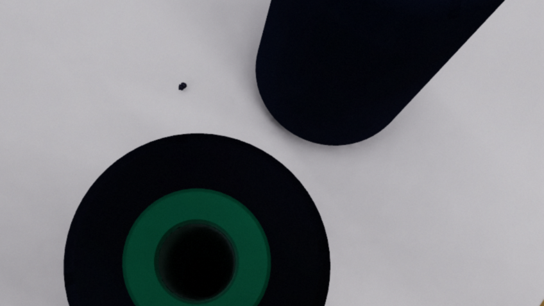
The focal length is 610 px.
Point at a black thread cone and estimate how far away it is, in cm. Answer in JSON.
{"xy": [208, 285], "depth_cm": 23.0}
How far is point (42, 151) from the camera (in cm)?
24.2
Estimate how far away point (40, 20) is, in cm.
24.9
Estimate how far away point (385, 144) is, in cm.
24.3
